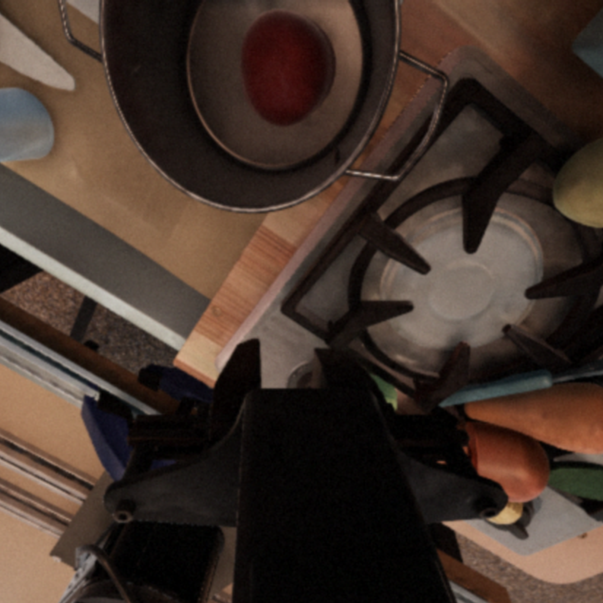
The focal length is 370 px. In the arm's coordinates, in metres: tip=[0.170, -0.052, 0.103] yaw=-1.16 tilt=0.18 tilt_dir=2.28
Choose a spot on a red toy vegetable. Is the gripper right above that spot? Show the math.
Red toy vegetable: pixel (283, 82)
Spot straight below the gripper: (301, 296)
Offset right in the picture ≈ -0.008 m
Offset up in the picture ≈ 0.097 m
Picture right, in the arm's axes = (cos(yaw), sin(yaw)) = (cos(-1.16), sin(-1.16)) = (0.399, -0.917)
Picture up, in the arm's axes = (-sin(yaw), cos(yaw)) = (0.917, 0.399)
Move = offset right × picture right + offset up × picture up = -0.008 × (0.399, -0.917) + 0.097 × (0.917, 0.399) = (0.086, 0.046) m
Goal = tip + move = (0.170, -0.052) + (0.086, 0.046) = (0.256, -0.006) m
Length of the move = √(0.086² + 0.046²) = 0.098 m
Lined up (within 0.02 m)? 0.098 ≥ 0.02, so no
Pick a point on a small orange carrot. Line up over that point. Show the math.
Small orange carrot: pixel (548, 412)
Spot straight below the gripper: (301, 296)
Offset right in the picture ≈ 0.122 m
Offset up in the picture ≈ -0.037 m
Picture right, in the arm's axes = (cos(yaw), sin(yaw)) = (cos(-1.16), sin(-1.16)) = (0.399, -0.917)
Picture up, in the arm's axes = (-sin(yaw), cos(yaw)) = (0.917, 0.399)
Move = offset right × picture right + offset up × picture up = 0.122 × (0.399, -0.917) + (-0.037) × (0.917, 0.399) = (0.015, -0.127) m
Goal = tip + move = (0.170, -0.052) + (0.015, -0.127) = (0.185, -0.179) m
Length of the move = √(0.015² + (-0.127)²) = 0.128 m
Lined up already (within 0.02 m)? 0.128 ≥ 0.02, so no
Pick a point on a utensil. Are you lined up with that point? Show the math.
Utensil: pixel (472, 393)
Spot straight below the gripper: (301, 296)
Offset right in the picture ≈ 0.098 m
Offset up in the picture ≈ -0.048 m
Picture right, in the arm's axes = (cos(yaw), sin(yaw)) = (cos(-1.16), sin(-1.16)) = (0.399, -0.917)
Picture up, in the arm's axes = (-sin(yaw), cos(yaw)) = (0.917, 0.399)
Move = offset right × picture right + offset up × picture up = 0.098 × (0.399, -0.917) + (-0.048) × (0.917, 0.399) = (-0.005, -0.109) m
Goal = tip + move = (0.170, -0.052) + (-0.005, -0.109) = (0.165, -0.161) m
Length of the move = √((-0.005)² + (-0.109)²) = 0.109 m
Lined up (within 0.02 m)? 0.109 ≥ 0.02, so no
